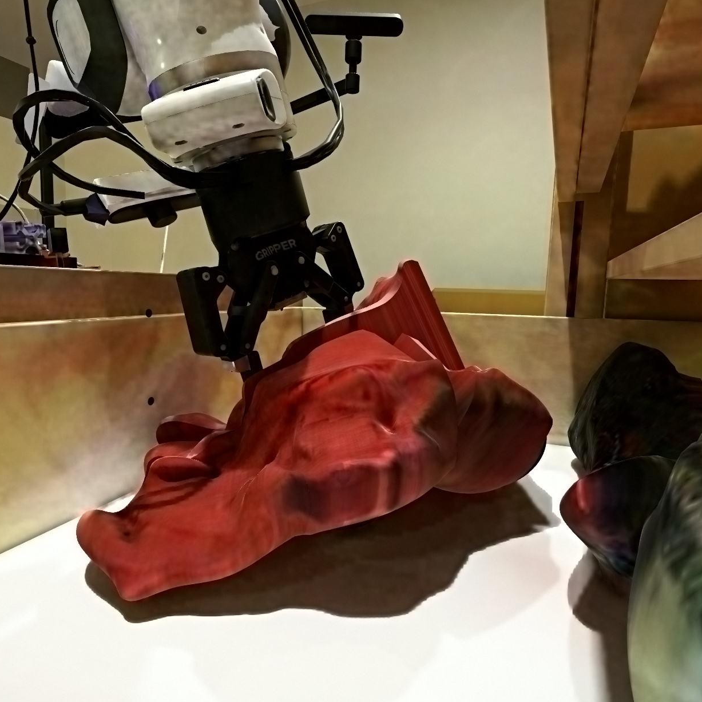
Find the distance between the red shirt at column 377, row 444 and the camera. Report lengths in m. 0.254 m
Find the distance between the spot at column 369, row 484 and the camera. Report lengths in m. 0.242 m
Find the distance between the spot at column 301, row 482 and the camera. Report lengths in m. 0.244 m
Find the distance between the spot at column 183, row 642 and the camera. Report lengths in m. 0.236 m
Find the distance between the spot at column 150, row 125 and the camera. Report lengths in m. 0.252 m
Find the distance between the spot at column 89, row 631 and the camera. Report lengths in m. 0.241 m
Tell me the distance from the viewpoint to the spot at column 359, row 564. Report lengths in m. 0.305 m
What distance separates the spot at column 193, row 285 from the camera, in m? 0.308 m
